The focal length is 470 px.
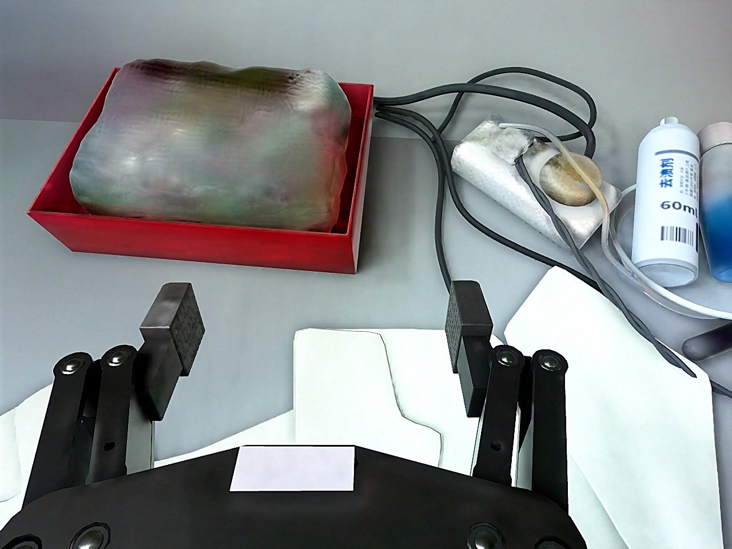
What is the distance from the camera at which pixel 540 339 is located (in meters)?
0.315

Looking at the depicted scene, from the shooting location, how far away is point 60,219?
1.022 ft

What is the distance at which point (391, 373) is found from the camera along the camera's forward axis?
1.004 feet

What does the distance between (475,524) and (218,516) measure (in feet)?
0.133

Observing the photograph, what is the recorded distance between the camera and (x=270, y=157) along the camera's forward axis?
12.33 inches

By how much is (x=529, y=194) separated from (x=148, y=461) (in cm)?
30.8

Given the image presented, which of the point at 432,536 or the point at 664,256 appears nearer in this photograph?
the point at 432,536

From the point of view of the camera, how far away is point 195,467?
0.081 metres

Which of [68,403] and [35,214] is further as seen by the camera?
[35,214]

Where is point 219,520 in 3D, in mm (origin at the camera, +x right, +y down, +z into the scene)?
(-23, 39, 75)

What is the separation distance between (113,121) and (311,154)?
0.133 m

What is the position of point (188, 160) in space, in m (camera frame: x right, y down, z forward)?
(-0.114, -0.073, 0.306)

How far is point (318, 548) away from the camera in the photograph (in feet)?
0.234

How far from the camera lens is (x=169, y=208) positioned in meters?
0.306

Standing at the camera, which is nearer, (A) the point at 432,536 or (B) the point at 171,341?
(A) the point at 432,536

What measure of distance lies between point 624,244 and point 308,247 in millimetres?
234

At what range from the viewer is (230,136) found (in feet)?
1.035
